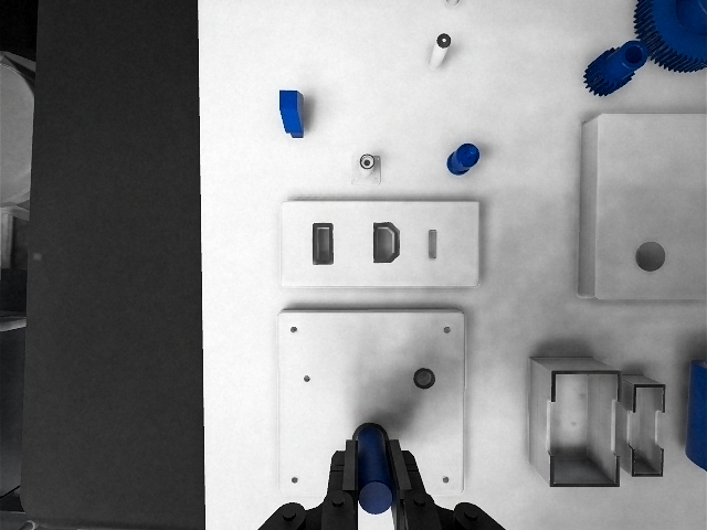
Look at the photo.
Fingertips to the small blue cylindrical connector, what's the distance? In centimetres, please. 17.0
To line the hand up with the small blue gear located at (615, 75), how far left or right, and how far up or down? In centimetres, please. Positive means right and up. 13.7, 21.1
Tell me how much farther the gripper must advance to line up with the small blue gear located at (615, 75). In centimetres, please. 1.4
